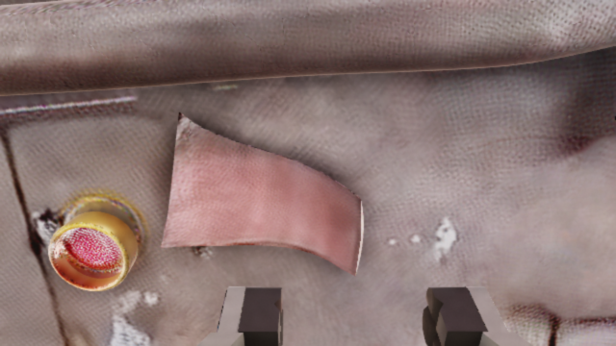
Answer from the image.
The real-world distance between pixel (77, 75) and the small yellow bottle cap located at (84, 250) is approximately 8.4 cm.
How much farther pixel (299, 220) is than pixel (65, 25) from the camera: 4.9 cm.
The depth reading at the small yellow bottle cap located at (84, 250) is 18.3 cm.
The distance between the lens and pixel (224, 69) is 13.5 cm.
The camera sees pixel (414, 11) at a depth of 12.5 cm.
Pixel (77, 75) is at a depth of 13.4 cm.
